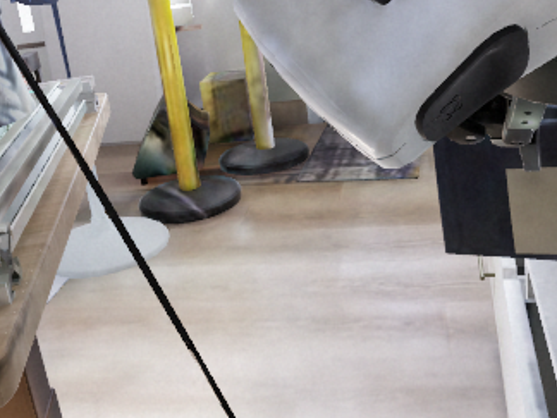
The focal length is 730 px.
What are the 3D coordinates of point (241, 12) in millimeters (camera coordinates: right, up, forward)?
(-10, 51, 186)

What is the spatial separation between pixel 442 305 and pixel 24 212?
4.579 feet

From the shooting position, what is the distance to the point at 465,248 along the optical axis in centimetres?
64.6

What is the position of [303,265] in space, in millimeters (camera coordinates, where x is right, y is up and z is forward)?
(68, -155, 2050)

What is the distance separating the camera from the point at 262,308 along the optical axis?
1.857 meters

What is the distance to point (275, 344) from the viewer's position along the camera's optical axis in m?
1.697

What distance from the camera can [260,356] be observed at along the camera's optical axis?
1.659 metres

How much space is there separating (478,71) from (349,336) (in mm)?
1569

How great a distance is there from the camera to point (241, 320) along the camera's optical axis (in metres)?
1.814

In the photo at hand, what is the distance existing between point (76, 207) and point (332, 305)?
126.9cm

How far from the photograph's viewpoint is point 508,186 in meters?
0.605

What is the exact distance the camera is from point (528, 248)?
0.621m

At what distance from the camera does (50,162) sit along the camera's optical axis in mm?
613

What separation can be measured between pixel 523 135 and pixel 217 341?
4.907 ft

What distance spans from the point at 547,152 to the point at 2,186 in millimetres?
408

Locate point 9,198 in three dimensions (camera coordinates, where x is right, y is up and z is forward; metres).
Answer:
(-0.177, 0.007, 0.478)

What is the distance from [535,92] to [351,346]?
1.476 m

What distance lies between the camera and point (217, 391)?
0.476 metres
